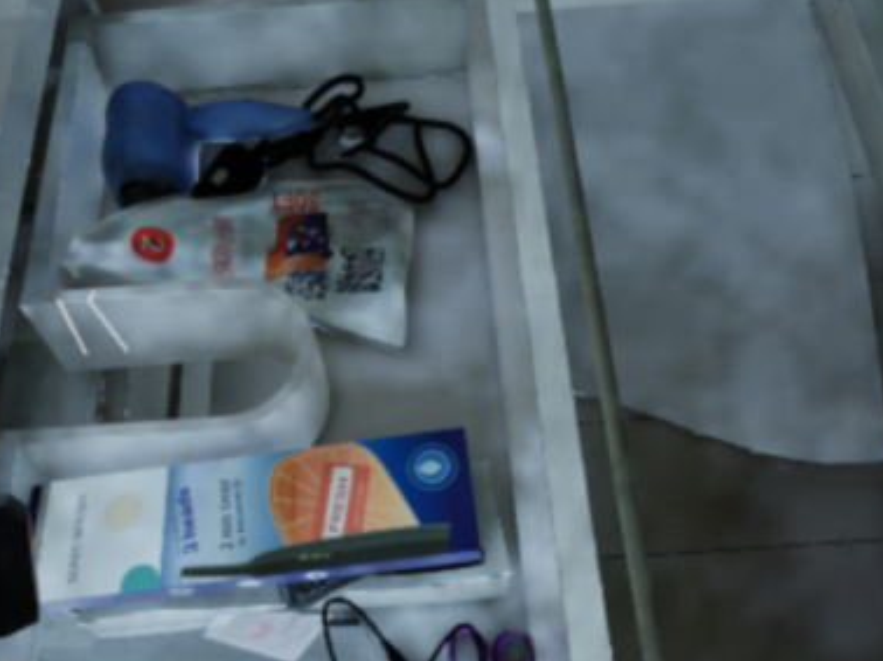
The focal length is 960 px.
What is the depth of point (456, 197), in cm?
79.1
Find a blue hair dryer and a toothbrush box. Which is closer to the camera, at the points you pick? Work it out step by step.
Blue hair dryer: at (162, 122), depth ≈ 76.8 cm
Toothbrush box: at (367, 519), depth ≈ 58.5 cm
Depths: 58.5 < 76.8
Closer: toothbrush box
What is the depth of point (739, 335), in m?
1.396
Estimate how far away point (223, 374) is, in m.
1.466
